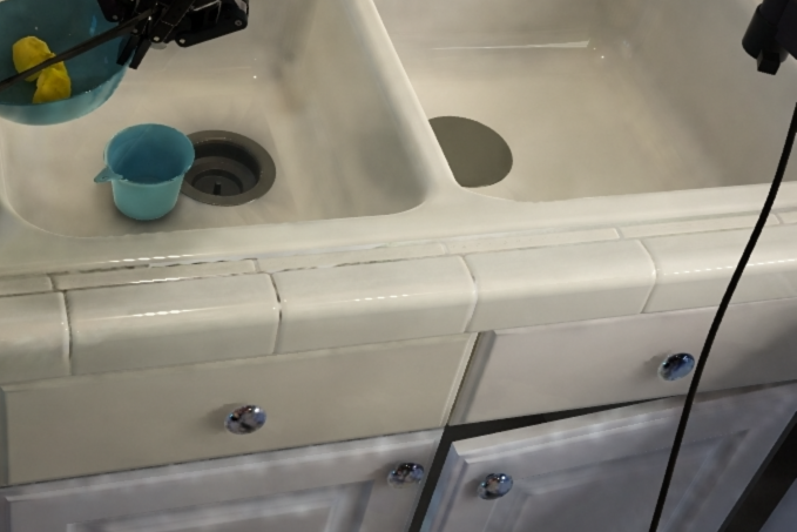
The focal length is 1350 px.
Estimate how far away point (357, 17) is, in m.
1.308
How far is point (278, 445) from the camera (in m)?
1.143
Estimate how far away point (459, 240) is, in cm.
108.2
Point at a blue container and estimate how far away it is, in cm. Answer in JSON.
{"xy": [135, 179], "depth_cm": 135.4}
